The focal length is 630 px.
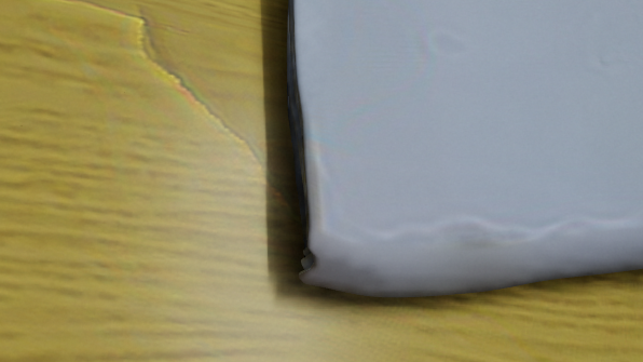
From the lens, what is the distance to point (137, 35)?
0.675 ft

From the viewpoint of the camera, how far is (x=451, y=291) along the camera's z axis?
0.613 feet

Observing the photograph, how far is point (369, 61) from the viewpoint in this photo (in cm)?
19.4

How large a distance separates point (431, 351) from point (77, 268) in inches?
4.37

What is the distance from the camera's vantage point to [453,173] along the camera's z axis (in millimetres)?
185

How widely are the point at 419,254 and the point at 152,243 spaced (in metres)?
0.078

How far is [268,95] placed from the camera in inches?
8.35

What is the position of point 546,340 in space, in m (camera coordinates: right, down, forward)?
(0.076, 0.054, 0.214)

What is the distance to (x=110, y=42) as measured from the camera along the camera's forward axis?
20.2 cm

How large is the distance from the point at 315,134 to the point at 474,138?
0.050 metres

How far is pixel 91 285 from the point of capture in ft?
0.588

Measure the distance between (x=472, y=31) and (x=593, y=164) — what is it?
58mm

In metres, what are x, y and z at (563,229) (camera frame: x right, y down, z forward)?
(0.072, 0.014, 0.188)

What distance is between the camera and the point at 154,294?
0.183 metres

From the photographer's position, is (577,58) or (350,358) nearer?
(350,358)

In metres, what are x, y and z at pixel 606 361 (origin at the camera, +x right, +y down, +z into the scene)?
(0.099, 0.062, 0.218)

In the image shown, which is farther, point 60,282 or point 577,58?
point 577,58

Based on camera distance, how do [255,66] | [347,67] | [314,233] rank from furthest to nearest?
[255,66] → [347,67] → [314,233]

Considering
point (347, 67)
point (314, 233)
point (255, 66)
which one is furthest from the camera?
point (255, 66)

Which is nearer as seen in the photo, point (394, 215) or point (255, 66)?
point (394, 215)

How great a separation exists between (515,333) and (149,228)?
124 mm

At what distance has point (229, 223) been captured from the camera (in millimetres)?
196

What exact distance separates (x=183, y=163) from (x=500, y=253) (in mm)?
99
